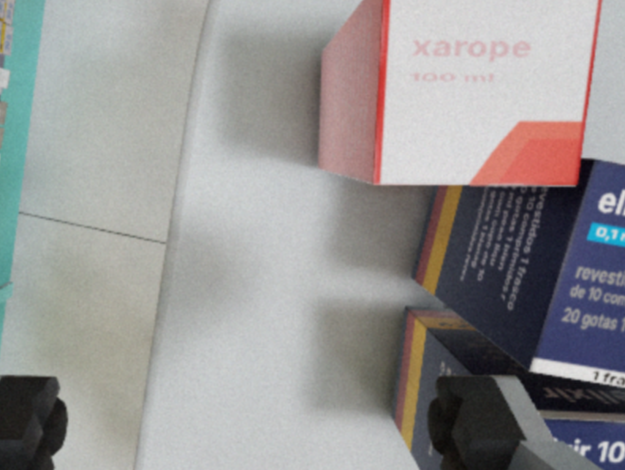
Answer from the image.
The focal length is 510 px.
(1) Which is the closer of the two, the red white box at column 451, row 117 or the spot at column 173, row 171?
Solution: the red white box at column 451, row 117
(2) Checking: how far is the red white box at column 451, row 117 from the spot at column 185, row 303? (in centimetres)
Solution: 17.4cm
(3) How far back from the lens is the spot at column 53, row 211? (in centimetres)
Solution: 95.5cm
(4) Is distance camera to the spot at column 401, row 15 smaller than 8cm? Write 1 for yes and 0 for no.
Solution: 0
